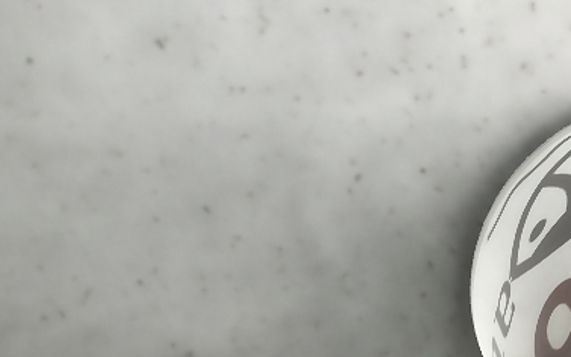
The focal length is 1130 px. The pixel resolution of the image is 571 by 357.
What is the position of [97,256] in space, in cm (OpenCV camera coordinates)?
(-4.2, 1.8, 25.5)

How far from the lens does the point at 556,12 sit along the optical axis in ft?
0.776

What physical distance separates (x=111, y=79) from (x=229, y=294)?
55 millimetres

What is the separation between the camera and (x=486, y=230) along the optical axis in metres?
0.230

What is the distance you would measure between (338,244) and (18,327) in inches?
2.98

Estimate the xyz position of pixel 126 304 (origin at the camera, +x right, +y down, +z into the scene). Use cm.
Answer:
(-3.6, 2.9, 25.7)

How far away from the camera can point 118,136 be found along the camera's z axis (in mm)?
249

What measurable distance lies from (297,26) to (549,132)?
59 millimetres

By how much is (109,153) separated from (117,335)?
42 millimetres

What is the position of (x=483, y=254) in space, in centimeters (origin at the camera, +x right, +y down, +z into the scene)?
(4.0, 1.5, 22.6)

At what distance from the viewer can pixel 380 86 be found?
242 millimetres

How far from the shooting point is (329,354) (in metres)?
0.257

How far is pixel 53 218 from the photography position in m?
0.254

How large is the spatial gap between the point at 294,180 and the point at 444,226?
35mm

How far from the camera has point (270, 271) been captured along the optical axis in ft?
0.831

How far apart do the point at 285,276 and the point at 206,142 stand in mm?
35

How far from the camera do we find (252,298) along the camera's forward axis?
0.255 m

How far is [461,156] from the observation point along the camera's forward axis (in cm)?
24.5
